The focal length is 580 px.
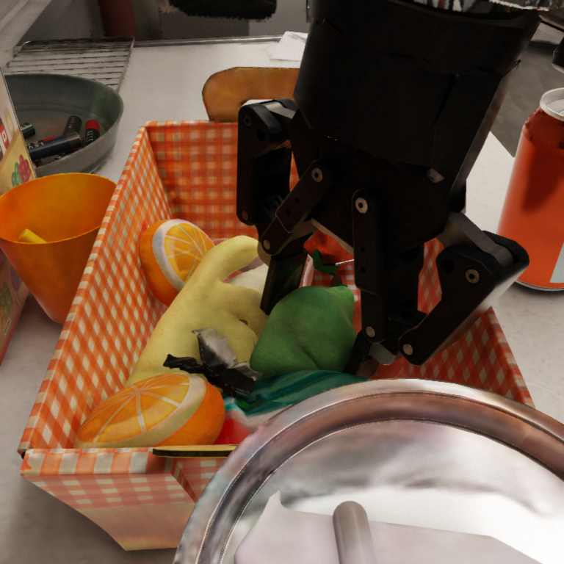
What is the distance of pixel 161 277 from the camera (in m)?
0.33

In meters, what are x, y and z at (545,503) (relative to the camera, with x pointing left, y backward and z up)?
(-0.049, -0.108, -0.041)

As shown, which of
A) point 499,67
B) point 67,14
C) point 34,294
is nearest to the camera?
point 499,67

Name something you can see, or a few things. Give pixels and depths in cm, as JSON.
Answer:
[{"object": "battery", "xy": [61, 146], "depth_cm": 52.7}]

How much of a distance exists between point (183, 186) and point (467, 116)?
0.25 metres

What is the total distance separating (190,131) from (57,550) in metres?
0.26

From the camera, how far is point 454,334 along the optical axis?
22.5 cm

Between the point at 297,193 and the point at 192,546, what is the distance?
0.17 m

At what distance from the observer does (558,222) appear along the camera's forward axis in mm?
357

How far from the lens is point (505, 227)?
39.0 cm

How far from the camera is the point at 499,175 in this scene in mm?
523

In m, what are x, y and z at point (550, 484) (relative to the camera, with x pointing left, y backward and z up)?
(-0.052, -0.111, -0.039)

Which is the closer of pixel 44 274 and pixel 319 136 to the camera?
pixel 319 136

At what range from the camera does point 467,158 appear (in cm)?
20.2

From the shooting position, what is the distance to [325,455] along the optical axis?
117 mm

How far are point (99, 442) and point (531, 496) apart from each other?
152 mm

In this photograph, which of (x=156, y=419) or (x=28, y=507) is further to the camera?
(x=28, y=507)

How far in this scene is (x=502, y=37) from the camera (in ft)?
0.56
